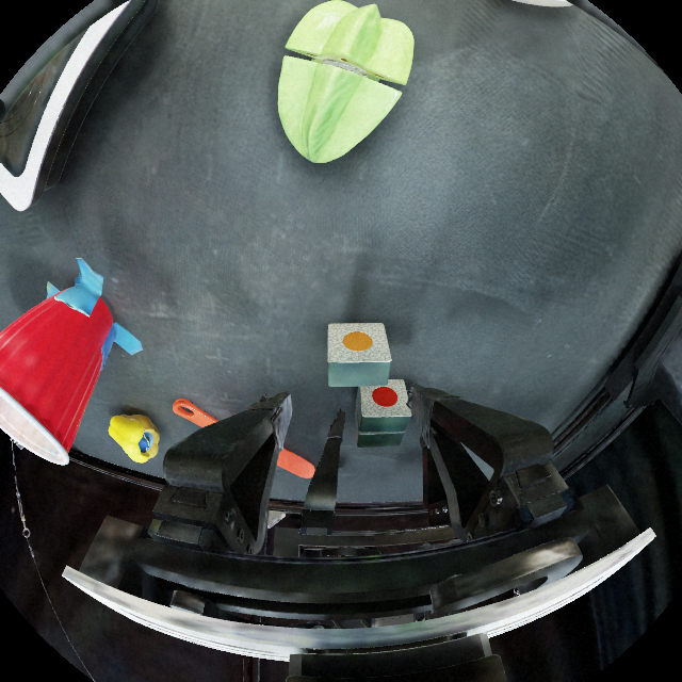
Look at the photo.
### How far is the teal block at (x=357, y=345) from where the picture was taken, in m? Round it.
0.17 meters.

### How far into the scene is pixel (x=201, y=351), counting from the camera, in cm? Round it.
21 centimeters.

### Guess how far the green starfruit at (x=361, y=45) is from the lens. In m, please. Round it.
0.06 meters.

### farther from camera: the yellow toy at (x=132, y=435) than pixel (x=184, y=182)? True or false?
True.

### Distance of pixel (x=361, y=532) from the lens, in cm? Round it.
15 centimeters.

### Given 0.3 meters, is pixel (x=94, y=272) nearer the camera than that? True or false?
True.

